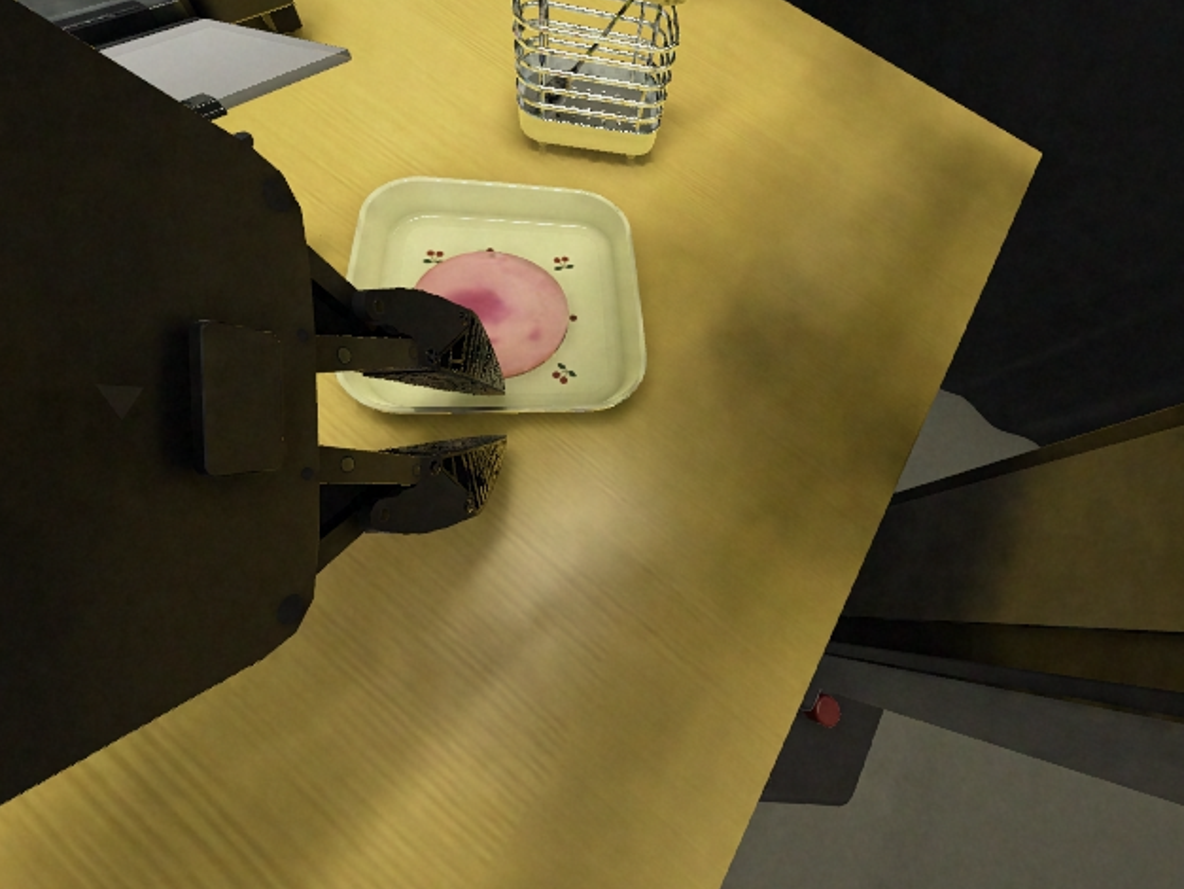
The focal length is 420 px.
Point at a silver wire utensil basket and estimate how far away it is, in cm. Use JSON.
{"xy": [621, 93], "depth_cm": 32.9}
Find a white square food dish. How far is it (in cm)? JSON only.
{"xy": [591, 373], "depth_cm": 24.1}
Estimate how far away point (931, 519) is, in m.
0.29
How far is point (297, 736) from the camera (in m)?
0.16
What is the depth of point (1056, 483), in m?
0.23
